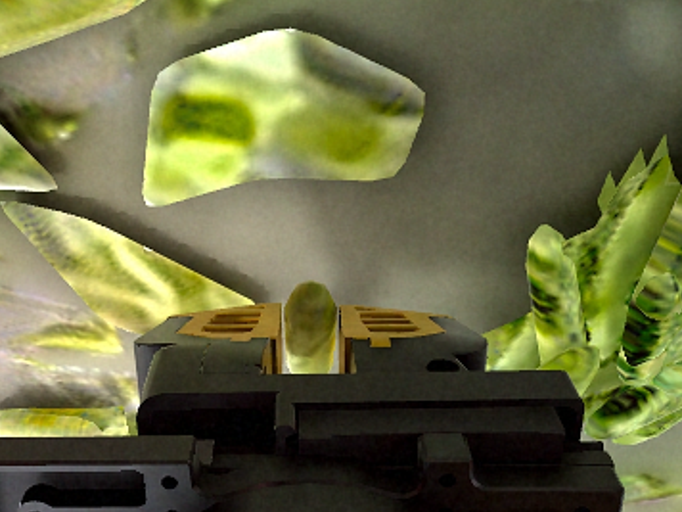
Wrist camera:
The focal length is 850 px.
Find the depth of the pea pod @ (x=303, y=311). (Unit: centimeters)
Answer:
19.8
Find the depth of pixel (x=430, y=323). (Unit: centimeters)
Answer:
18.1
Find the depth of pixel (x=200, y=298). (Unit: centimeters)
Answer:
23.9
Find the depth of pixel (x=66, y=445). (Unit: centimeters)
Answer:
12.3
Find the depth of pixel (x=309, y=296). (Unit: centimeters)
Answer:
19.5
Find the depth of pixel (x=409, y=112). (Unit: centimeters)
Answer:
19.5
